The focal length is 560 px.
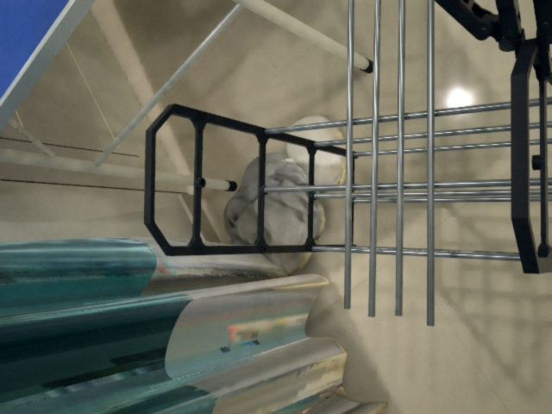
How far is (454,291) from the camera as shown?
45.56 inches

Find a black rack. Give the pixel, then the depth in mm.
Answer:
(524, 246), 412 mm

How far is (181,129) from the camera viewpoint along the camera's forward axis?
1652 millimetres

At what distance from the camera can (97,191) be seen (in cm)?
135.7

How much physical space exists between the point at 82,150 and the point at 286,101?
0.535 m

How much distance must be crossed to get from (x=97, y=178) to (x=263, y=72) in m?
0.507

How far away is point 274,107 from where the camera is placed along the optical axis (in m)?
1.450

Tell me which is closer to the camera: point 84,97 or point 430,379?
point 430,379

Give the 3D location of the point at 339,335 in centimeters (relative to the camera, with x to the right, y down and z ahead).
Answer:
(14.9, 30.3, 131.5)

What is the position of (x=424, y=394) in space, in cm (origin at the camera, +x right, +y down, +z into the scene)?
(31.6, 39.9, 118.8)

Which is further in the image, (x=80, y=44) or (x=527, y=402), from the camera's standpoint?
(x=80, y=44)

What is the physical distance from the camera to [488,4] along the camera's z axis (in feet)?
3.727

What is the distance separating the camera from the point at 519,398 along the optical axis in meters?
1.077

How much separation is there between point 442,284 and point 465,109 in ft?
2.007

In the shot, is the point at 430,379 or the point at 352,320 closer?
the point at 430,379

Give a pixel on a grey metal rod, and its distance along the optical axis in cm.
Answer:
(398, 294), 67.0 cm

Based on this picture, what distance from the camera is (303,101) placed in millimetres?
1398

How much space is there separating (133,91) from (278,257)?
0.817 meters

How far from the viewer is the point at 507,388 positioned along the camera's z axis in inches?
42.92
